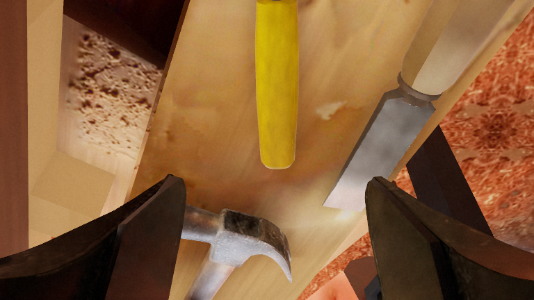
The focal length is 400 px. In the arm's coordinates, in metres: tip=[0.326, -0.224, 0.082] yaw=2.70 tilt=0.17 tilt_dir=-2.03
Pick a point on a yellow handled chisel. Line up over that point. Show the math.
Yellow handled chisel: at (277, 23)
Where the gripper would land: (272, 50)
Error right in the image: about 0.003 m
Error up in the image: about 0.013 m
Image right, in the arm's axes = (cos(yaw), sin(yaw)) = (cos(2.70), sin(2.70)) = (-0.904, 0.427)
Image up, in the arm's axes = (-sin(yaw), cos(yaw)) = (-0.427, -0.904)
Move = error right * image right + error up * image up = 0.003 * (-0.904, 0.427) + 0.013 * (-0.427, -0.904) = (-0.008, -0.010) m
New position = tip + move = (0.326, -0.224) + (-0.008, -0.010) = (0.318, -0.234) m
Distance to move = sqrt((-0.008)^2 + (-0.010)^2) = 0.013 m
Lined up before moving (within 0.02 m)? 0.013 < 0.02, so yes
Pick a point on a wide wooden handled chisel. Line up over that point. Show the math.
Wide wooden handled chisel: at (393, 125)
Where the gripper would land: (272, 50)
Error right in the image: about 0.073 m
Error up in the image: about -0.052 m
Image right, in the arm's axes = (cos(yaw), sin(yaw)) = (cos(2.70), sin(2.70)) = (-0.904, 0.427)
Image up, in the arm's axes = (-sin(yaw), cos(yaw)) = (-0.427, -0.904)
Move = error right * image right + error up * image up = 0.073 * (-0.904, 0.427) + (-0.052) * (-0.427, -0.904) = (-0.044, 0.078) m
New position = tip + move = (0.326, -0.224) + (-0.044, 0.078) = (0.282, -0.146) m
Distance to move = sqrt((-0.044)^2 + 0.078^2) = 0.090 m
Lined up before moving (within 0.02 m)? 0.090 >= 0.02, so no
